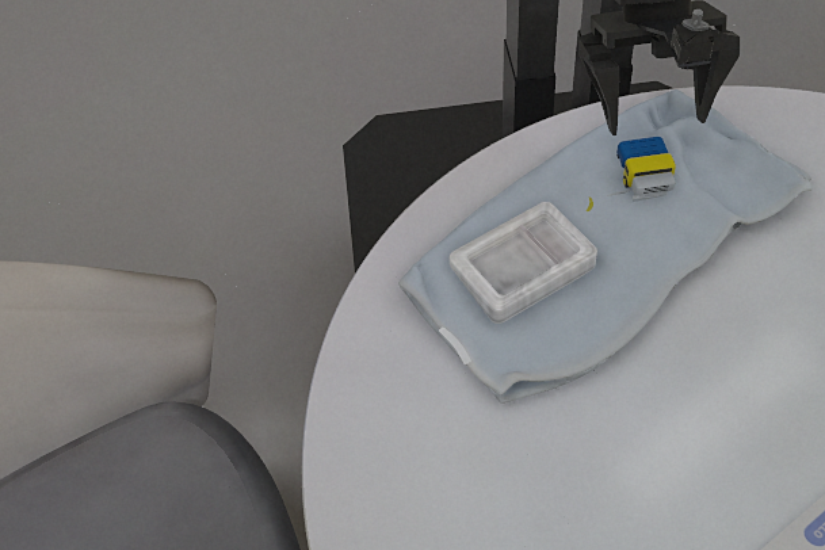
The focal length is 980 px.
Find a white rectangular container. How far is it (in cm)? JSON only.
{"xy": [495, 258], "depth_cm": 87.9}
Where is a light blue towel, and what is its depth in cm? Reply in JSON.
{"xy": [554, 333], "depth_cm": 84.1}
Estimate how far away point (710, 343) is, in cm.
84.0
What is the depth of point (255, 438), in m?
1.587
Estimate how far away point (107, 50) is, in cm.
221.7
